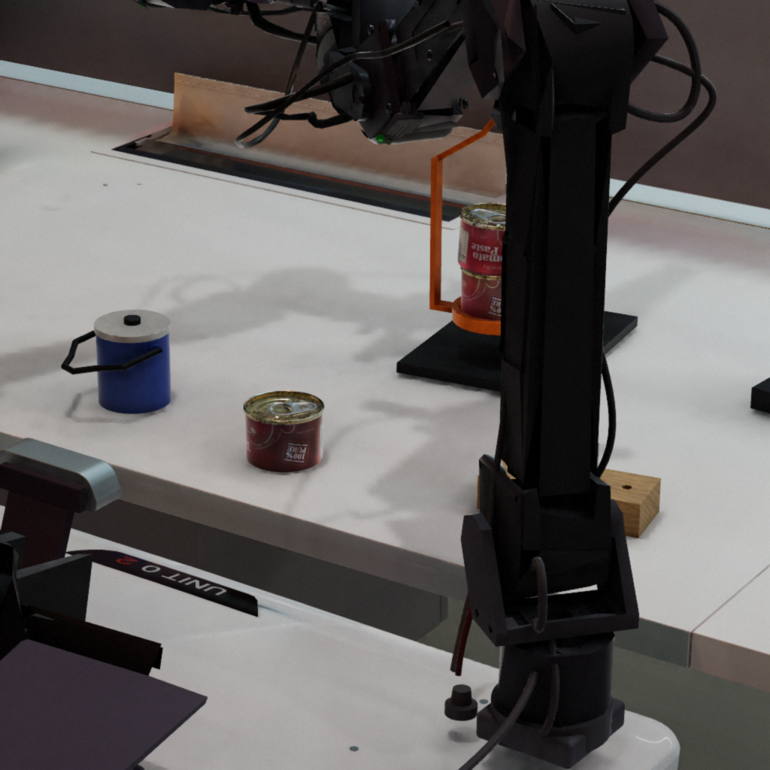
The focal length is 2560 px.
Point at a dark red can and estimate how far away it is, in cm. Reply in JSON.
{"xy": [293, 438], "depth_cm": 170.8}
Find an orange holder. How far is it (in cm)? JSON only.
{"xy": [477, 326], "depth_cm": 185.1}
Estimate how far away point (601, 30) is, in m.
1.247
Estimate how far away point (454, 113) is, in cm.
147.2
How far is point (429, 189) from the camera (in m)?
2.309
